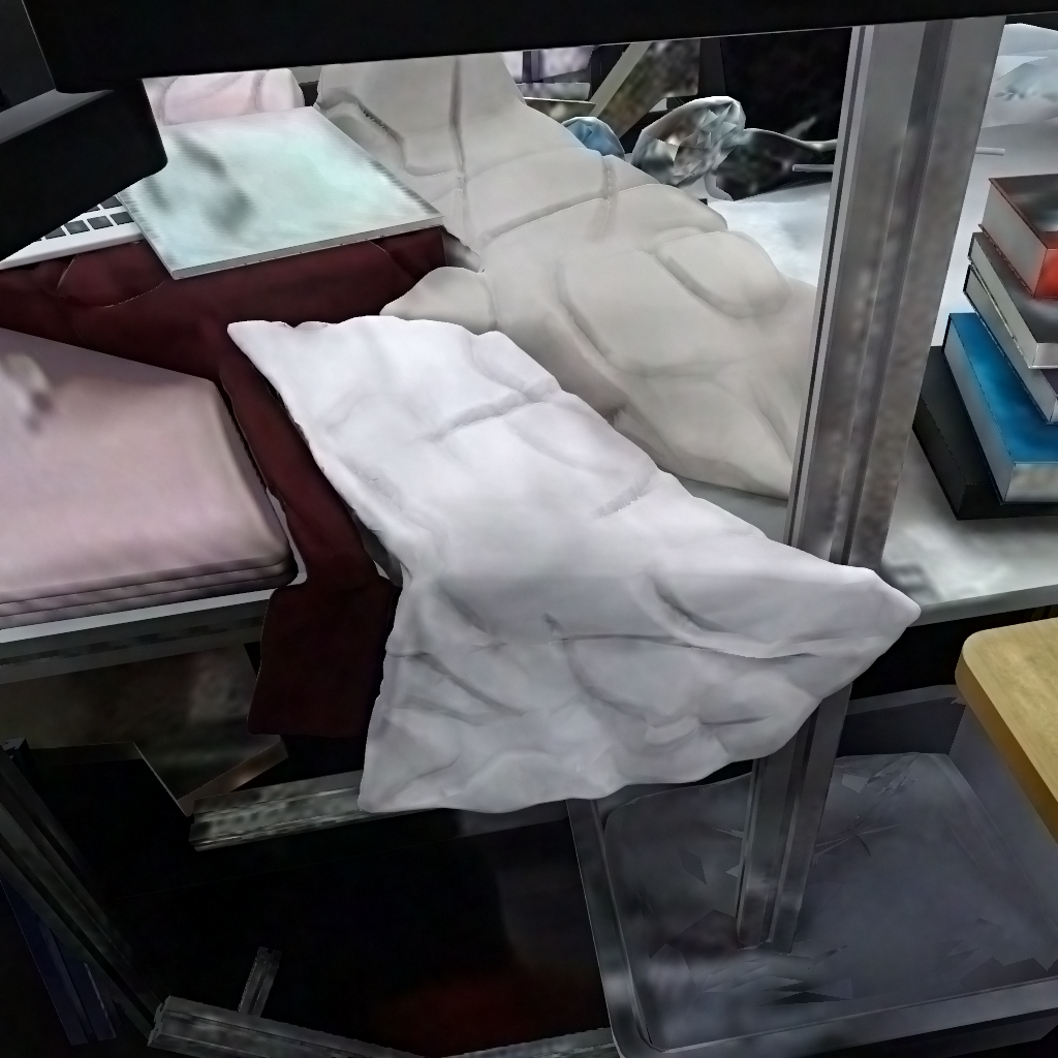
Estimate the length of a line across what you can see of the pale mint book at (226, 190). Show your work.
Physical size ≈ 23.3 cm
Edge pixels: (128, 211), (378, 160)
Size in pixels = √((378 - 128)² + (211 - 160)²) = 255 px
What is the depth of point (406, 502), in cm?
62.2
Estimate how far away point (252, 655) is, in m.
1.15
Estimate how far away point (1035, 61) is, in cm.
117.8
